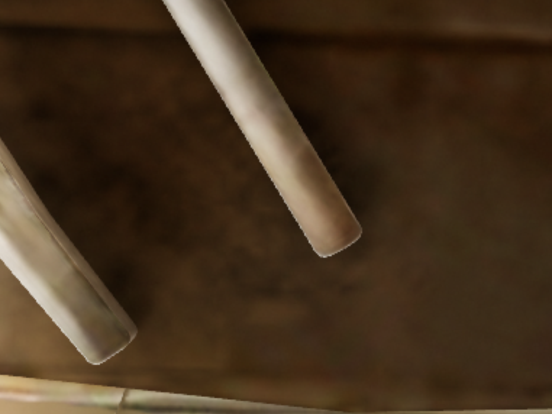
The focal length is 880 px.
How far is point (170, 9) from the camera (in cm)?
26.7
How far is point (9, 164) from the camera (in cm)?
26.3
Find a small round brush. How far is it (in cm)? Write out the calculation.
Location: (245, 67)
Opposite edges: (210, 78), (254, 51)
Span in pixels = √((254 − 210)² + (78 − 51)²) = 52 px
Actual span ≈ 1.6 cm
Distance from the camera = focal length × actual span / span in pixels = 880 × 1.6 / 52 = 27.1 cm
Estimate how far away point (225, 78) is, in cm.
26.3
